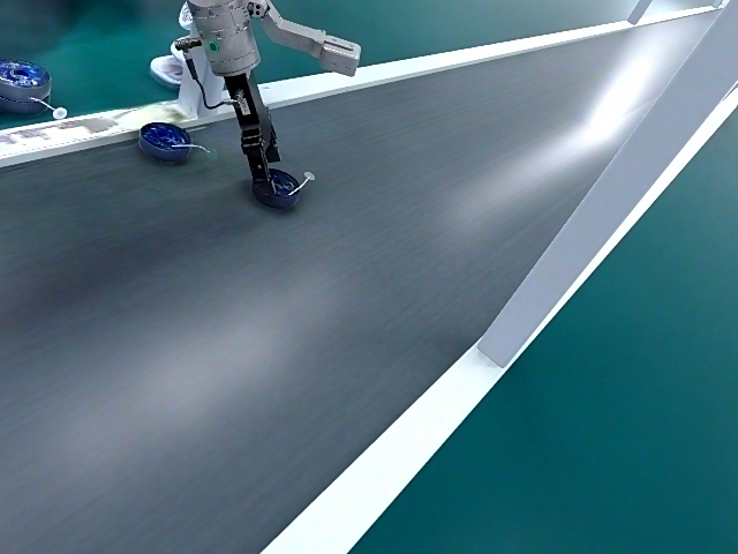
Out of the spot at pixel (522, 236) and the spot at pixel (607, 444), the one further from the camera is the spot at pixel (522, 236).
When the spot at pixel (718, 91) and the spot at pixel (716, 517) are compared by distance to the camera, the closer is the spot at pixel (718, 91).
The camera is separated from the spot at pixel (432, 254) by 0.84 metres.
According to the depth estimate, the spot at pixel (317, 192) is 0.85 metres from the camera.
